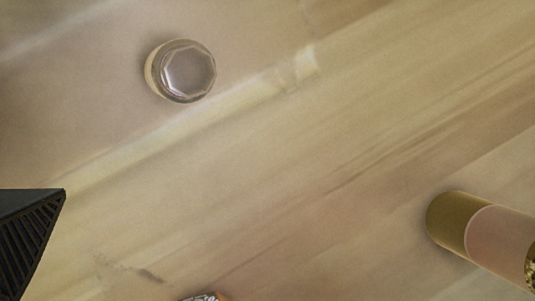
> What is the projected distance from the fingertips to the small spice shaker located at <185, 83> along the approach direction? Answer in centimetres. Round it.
16
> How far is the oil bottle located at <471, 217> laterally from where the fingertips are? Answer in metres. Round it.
0.19 right
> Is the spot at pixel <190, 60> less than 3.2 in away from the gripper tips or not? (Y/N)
N
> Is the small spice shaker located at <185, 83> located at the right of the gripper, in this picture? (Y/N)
Y
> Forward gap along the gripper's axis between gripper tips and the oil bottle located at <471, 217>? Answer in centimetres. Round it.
24
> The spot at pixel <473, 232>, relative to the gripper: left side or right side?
right
